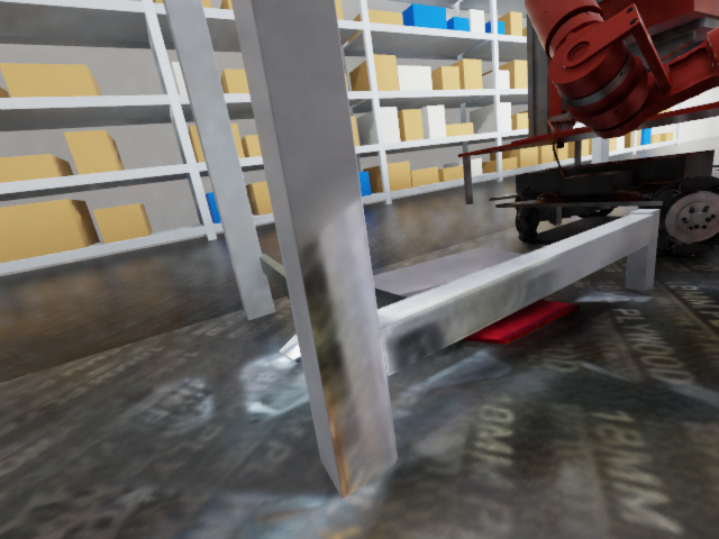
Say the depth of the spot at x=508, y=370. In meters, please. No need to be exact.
0.37 metres
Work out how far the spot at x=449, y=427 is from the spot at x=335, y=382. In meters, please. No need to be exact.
0.14 metres
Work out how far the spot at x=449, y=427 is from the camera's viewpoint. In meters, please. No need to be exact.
0.30 metres
